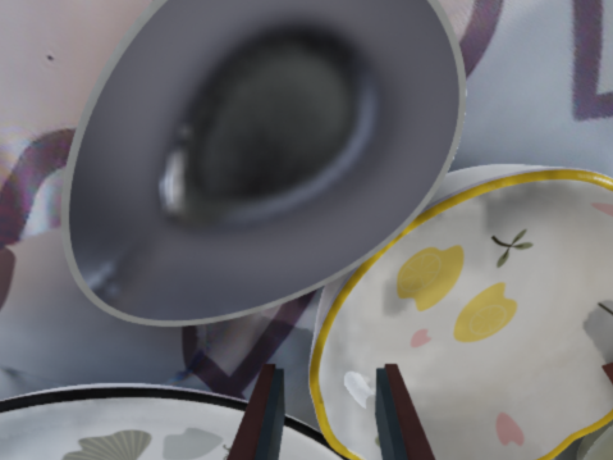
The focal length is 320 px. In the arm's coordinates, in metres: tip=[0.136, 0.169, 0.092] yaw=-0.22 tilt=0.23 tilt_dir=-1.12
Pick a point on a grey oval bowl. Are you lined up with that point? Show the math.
Grey oval bowl: pixel (182, 154)
Going straight down, the gripper lands at: (323, 351)
Gap right in the picture ≈ -0.050 m
Gap up in the picture ≈ 0.075 m
Picture right, in the arm's axes = (cos(yaw), sin(yaw)) = (cos(-0.22), sin(-0.22)) = (0.976, -0.218)
Picture up, in the arm's axes = (-sin(yaw), cos(yaw)) = (0.218, 0.976)
Move = gap right × picture right + gap up × picture up = -0.050 × (0.976, -0.218) + 0.075 × (0.218, 0.976) = (-0.032, 0.084) m
Target = tip + move = (0.136, 0.169) + (-0.032, 0.084) = (0.104, 0.253) m
Length of the move = √((-0.032)² + 0.084²) = 0.090 m
Lined up (within 0.02 m)? 0.090 ≥ 0.02, so no
